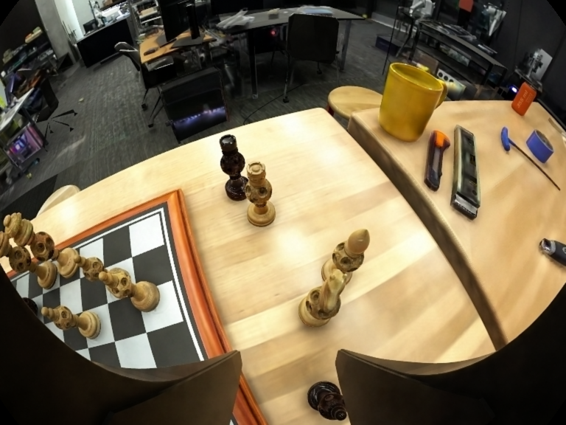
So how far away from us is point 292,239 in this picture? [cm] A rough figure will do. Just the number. 24
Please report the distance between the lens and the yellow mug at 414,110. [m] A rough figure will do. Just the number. 0.27
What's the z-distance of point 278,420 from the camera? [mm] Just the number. 143
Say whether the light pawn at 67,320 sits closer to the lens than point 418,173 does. Yes
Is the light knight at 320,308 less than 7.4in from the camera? Yes
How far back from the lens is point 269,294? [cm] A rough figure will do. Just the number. 21
